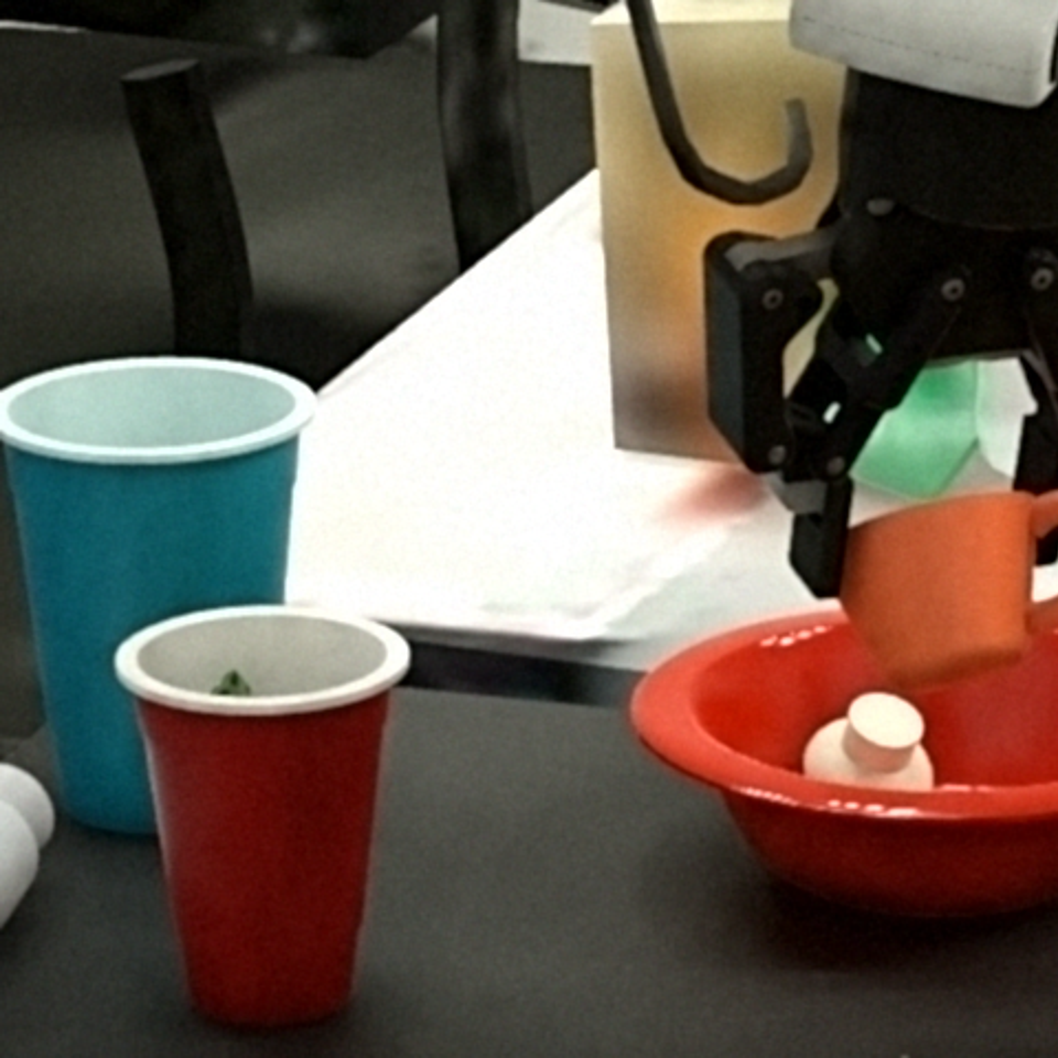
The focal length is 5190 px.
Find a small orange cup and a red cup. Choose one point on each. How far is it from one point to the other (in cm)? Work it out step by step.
Small orange cup: pixel (975, 611), depth ≈ 135.7 cm
Red cup: pixel (287, 836), depth ≈ 138.3 cm
Offset in the image plane ≈ 19.2 cm
Depth offset = 138.3 - 135.7 = 2.6 cm
Straight-line distance = √(offset in the image plane² + depth offset²) = √(19.2² + 2.6²) = 19.4 cm
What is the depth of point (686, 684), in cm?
152.1
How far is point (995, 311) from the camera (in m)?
1.338
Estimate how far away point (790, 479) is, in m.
1.343
